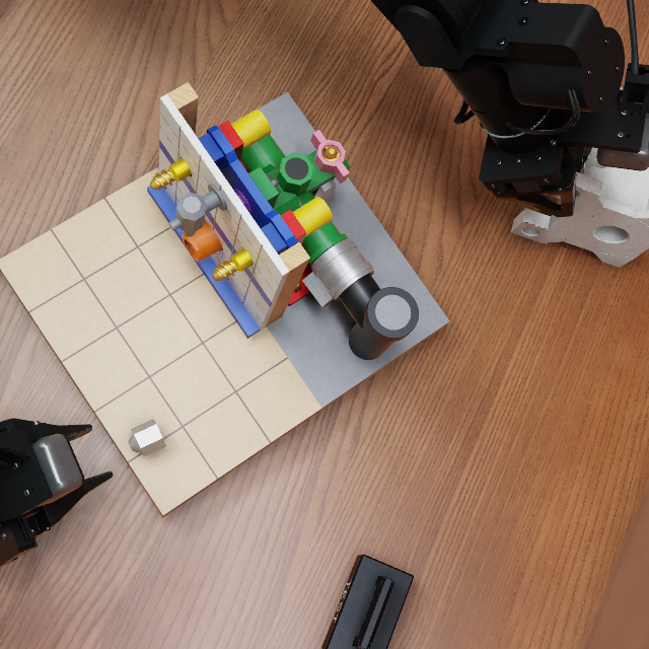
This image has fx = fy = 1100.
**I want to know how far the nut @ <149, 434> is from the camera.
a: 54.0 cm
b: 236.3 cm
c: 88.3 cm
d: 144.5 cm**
c: 88.3 cm

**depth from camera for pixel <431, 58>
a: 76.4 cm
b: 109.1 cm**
a: 76.4 cm

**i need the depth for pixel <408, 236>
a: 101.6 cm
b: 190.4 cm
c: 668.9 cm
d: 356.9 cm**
a: 101.6 cm

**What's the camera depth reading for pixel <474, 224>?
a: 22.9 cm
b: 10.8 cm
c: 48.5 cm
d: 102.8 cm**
d: 102.8 cm

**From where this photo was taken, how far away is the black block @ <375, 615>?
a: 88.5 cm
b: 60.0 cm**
a: 88.5 cm

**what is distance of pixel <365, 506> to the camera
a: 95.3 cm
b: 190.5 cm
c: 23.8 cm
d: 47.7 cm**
a: 95.3 cm

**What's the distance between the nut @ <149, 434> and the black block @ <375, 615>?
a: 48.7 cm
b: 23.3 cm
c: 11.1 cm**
b: 23.3 cm

